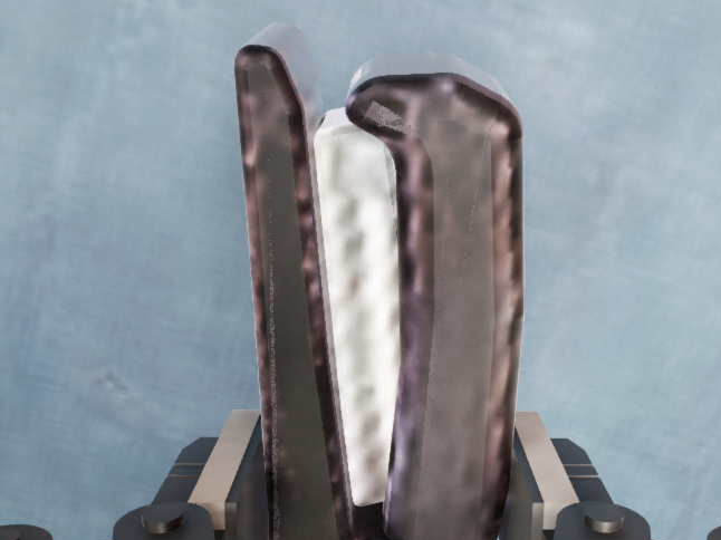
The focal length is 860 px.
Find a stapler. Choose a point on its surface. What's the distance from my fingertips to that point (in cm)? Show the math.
Where the fingertips would meet: pixel (385, 473), depth ≈ 15.1 cm
Stapler: pixel (349, 239), depth ≈ 12.6 cm
Ahead = object depth − fingertip depth = 12.6 − 15.1 = -2.5 cm
Right of the fingertips ≈ -0.4 cm
Down from the fingertips ≈ -4.1 cm
Straight-line distance = √(ahead² + right² + down²) = √((-2.5)² + (-0.4)² + (-4.1)²) = 4.8 cm
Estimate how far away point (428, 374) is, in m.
0.127
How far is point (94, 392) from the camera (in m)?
0.213
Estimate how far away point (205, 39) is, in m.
0.183
